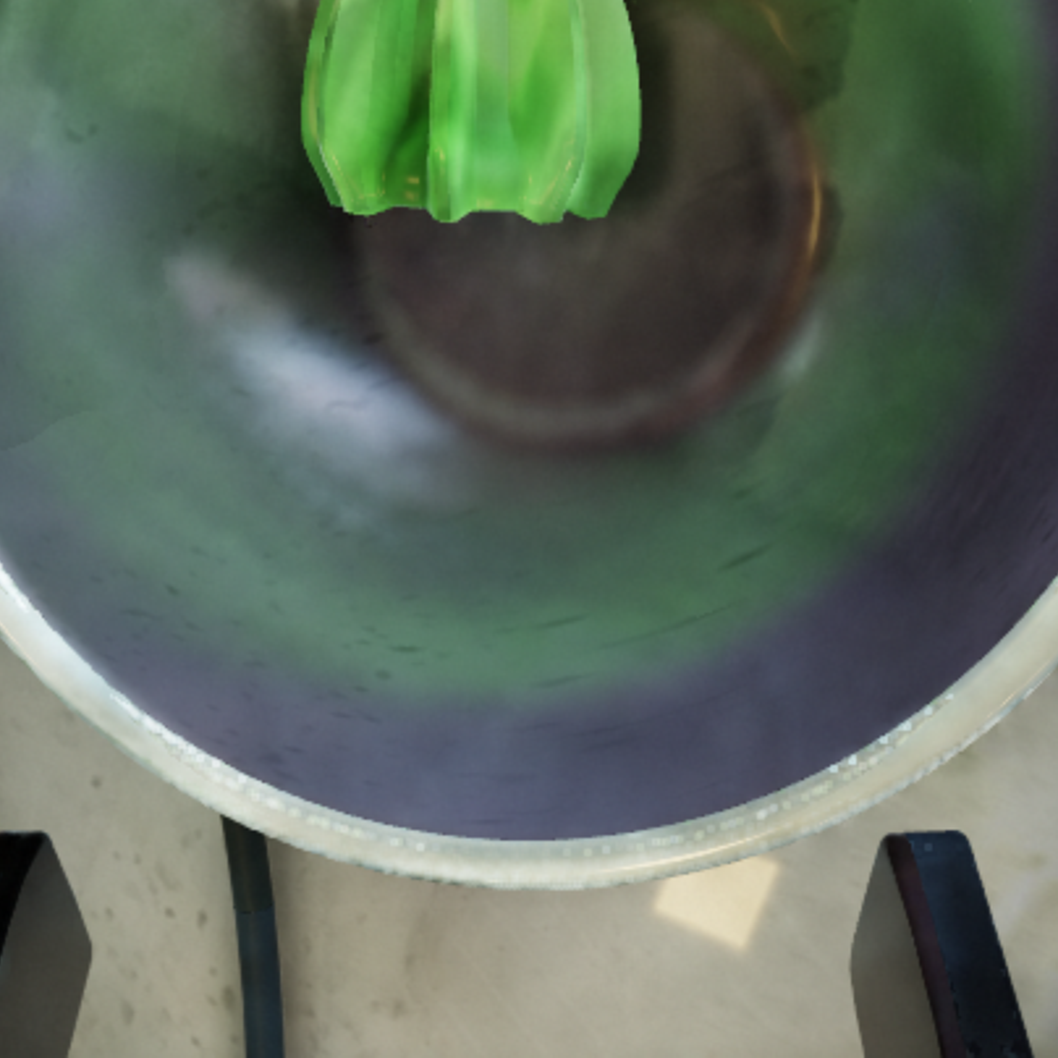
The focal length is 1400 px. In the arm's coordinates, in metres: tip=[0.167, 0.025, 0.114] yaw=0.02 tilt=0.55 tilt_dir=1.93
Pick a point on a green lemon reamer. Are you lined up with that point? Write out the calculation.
Green lemon reamer: pixel (415, 72)
Where the gripper would land: (647, 507)
Error right in the image ~ -0.034 m
Error up in the image ~ 0.076 m
Image right, in the arm's axes = (cos(yaw), sin(yaw)) = (cos(0.02), sin(0.02)) = (1.000, 0.020)
Image up, in the arm's axes = (-sin(yaw), cos(yaw)) = (-0.020, 1.000)
Move = error right * image right + error up * image up = -0.034 * (1.000, 0.020) + 0.076 * (-0.020, 1.000) = (-0.036, 0.075) m
New position = tip + move = (0.167, 0.025) + (-0.036, 0.075) = (0.131, 0.100) m
Length of the move = sqrt((-0.036)**2 + 0.075**2) = 0.083 m
Lined up (within 0.02 m)? 0.083 >= 0.02, so no
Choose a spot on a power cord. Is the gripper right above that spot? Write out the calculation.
Power cord: pixel (247, 870)
Where the gripper would land: (647, 507)
Error right in the image ~ -0.081 m
Error up in the image ~ -0.078 m
Image right, in the arm's axes = (cos(yaw), sin(yaw)) = (cos(0.02), sin(0.02)) = (1.000, 0.020)
Image up, in the arm's axes = (-sin(yaw), cos(yaw)) = (-0.020, 1.000)
Move = error right * image right + error up * image up = -0.081 * (1.000, 0.020) + (-0.078) * (-0.020, 1.000) = (-0.079, -0.080) m
New position = tip + move = (0.167, 0.025) + (-0.079, -0.080) = (0.088, -0.055) m
Length of the move = sqrt((-0.079)**2 + (-0.080)**2) = 0.112 m
Lined up (within 0.02 m)? 0.112 >= 0.02, so no
